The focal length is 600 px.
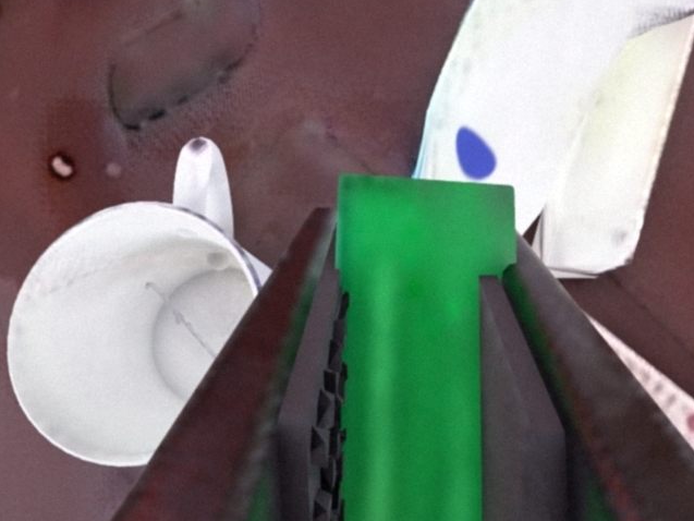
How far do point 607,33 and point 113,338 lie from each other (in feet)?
0.771

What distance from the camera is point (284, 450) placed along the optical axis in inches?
1.59

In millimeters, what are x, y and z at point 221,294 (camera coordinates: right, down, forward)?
(-60, 17, 293)

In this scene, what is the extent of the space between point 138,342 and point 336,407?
0.246 m

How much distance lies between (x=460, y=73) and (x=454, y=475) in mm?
226

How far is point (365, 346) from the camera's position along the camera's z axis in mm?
64

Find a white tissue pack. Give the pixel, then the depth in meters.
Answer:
(522, 57), 0.250 meters

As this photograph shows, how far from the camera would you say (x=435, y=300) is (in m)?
0.064

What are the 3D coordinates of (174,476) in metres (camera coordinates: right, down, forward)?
(-0.010, 0.012, 0.034)

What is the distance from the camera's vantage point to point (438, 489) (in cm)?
6.1

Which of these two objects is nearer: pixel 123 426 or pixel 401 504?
pixel 401 504

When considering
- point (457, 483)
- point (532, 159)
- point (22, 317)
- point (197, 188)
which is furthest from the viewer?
point (532, 159)

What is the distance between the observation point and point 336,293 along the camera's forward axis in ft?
0.198

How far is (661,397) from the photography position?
0.249 m

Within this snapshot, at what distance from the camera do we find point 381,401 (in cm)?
6.3

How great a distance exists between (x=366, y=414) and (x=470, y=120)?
0.198m

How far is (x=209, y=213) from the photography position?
0.865 feet

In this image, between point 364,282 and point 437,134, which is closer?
point 364,282
